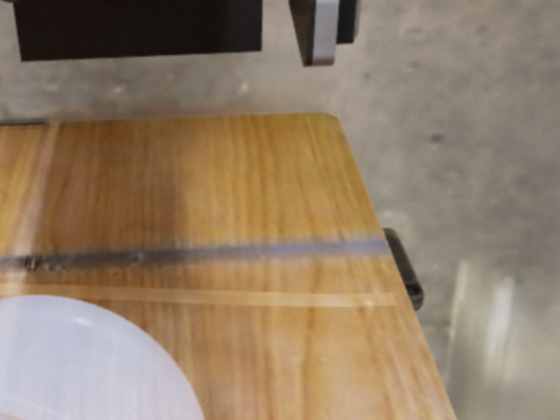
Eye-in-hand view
**Question:** Of the two, the point at (x=328, y=21) and the point at (x=142, y=74), which is closest to the camera? Answer in JSON.
**Answer:** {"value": "point at (x=328, y=21)"}

**Question:** how far apart the point at (x=505, y=95) and the point at (x=328, y=21)
I need it in cm. Answer in JSON.
**Answer:** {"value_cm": 61.0}

**Question:** Checking: how far is the point at (x=424, y=146) from my camera right now, in cm? Answer in JSON.
**Answer:** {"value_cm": 83.5}

